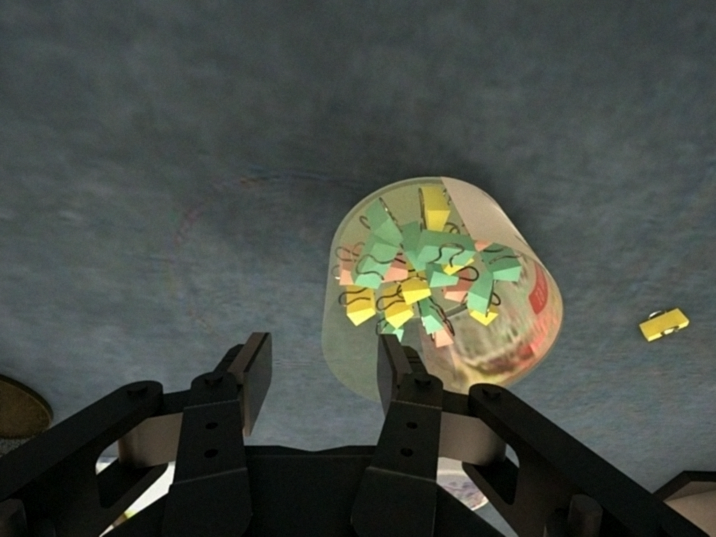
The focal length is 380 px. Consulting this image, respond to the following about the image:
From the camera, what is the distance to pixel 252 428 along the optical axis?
0.123 metres

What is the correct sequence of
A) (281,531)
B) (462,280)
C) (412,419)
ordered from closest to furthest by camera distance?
(281,531), (412,419), (462,280)

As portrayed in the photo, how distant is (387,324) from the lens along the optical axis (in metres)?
0.198

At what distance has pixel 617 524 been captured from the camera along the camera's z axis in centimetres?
6.6

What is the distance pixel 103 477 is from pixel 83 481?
0.019 m

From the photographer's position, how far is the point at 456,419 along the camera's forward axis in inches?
4.14

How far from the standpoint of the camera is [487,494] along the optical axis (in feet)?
0.329

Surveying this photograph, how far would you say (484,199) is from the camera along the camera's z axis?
0.155 m

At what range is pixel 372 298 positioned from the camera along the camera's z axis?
188mm

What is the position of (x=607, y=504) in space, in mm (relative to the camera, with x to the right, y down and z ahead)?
(45, 43, 69)

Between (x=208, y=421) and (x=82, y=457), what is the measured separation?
0.088ft

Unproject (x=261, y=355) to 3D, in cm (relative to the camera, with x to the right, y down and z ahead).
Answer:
(-3.4, 3.1, 13.5)

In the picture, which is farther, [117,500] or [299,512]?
[117,500]

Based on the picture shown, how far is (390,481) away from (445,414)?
4.7 cm

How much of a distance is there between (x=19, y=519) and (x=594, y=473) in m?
0.106

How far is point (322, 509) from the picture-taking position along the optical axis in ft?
0.220
